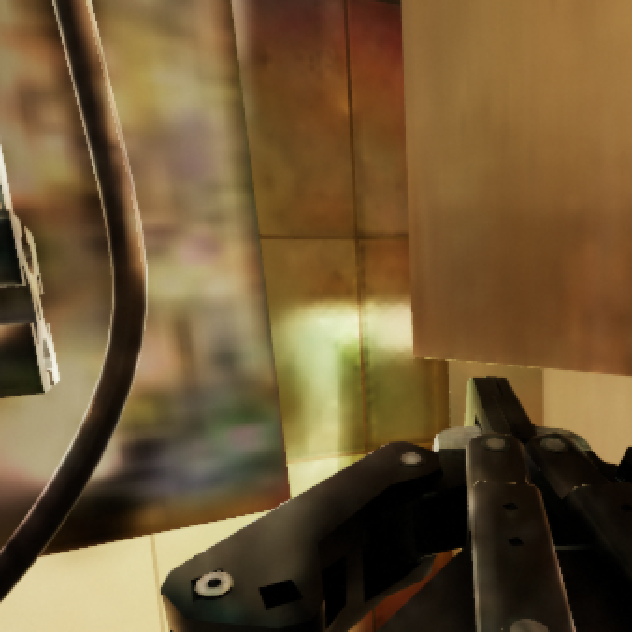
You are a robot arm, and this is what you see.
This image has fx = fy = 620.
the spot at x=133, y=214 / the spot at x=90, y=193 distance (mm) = 17
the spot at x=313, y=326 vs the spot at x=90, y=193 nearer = spot at x=90, y=193
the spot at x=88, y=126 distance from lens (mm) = 183
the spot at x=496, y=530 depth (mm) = 86
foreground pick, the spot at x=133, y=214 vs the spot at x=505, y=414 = spot at x=505, y=414
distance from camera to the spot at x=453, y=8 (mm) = 270
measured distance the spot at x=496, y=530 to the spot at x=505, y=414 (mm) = 57
